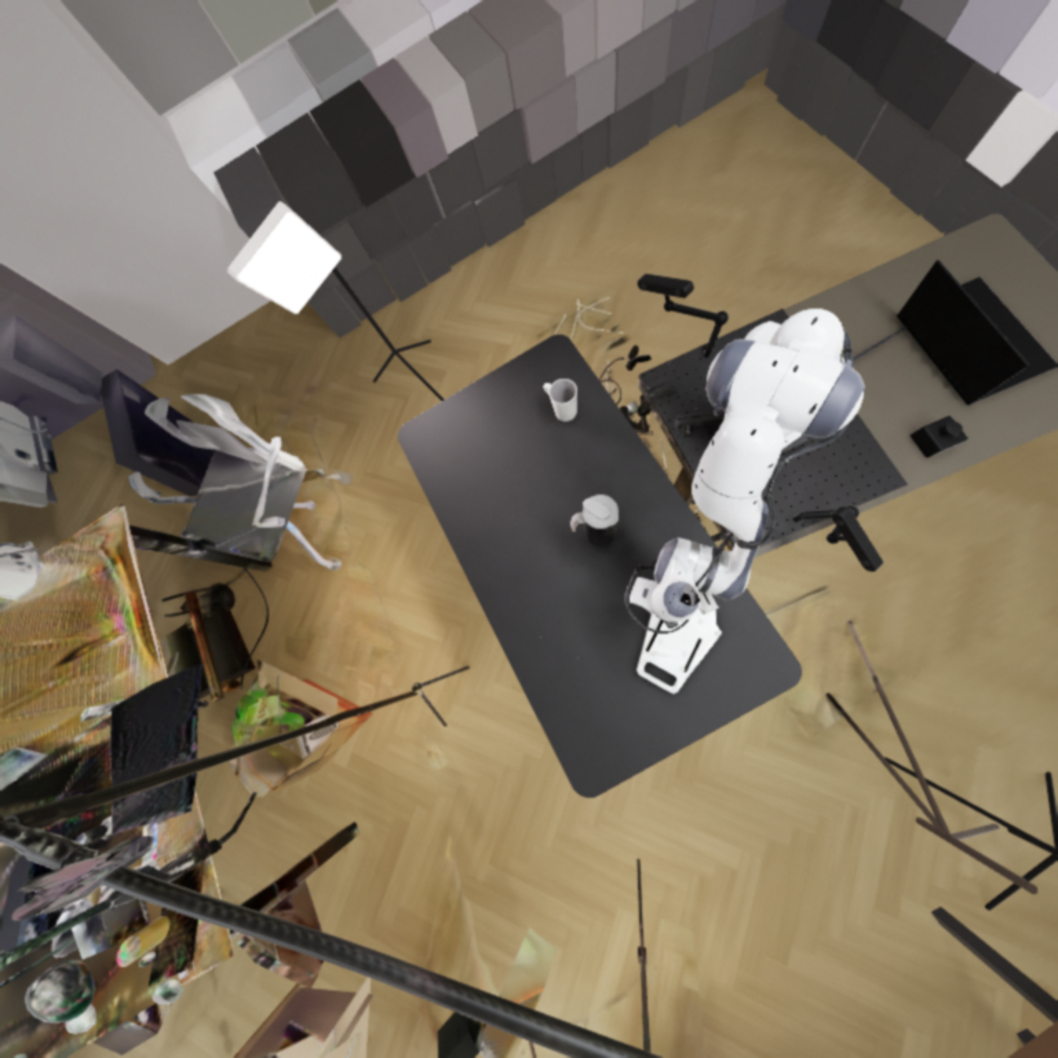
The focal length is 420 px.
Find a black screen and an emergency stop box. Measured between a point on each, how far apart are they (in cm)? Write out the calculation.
Black screen: at (971, 367), depth: about 112.0 cm
Emergency stop box: at (930, 445), depth: about 115.2 cm
Offset in the image plane: about 21.8 cm
Depth offset = 115.2 - 112.0 = 3.2 cm
Total distance = sqrt(offset in the image plane^2 + depth offset^2) = sqrt(21.8^2 + 3.2^2) = 22.0 cm
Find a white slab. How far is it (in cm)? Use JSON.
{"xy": [664, 655], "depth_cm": 114.3}
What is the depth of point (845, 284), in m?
1.33
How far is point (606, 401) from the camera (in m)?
1.36
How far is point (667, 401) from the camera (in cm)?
132.8
